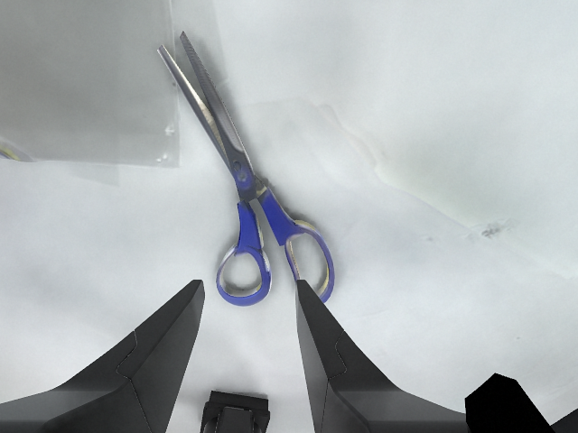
**Question:** What is the depth value of the blue handled scissors at <283, 223>? Tell me briefly.
**Answer:** Roughly 0.184 m from the viewpoint.

**Question:** Determine whether point <155, 416> or point <8, 18> is closer to the camera. Tell me briefly.
**Answer:** Point <155, 416> is in front.

**Question:** What's the depth to point <119, 405>? Tell me briefly.
**Answer:** Maybe 0.063 m.

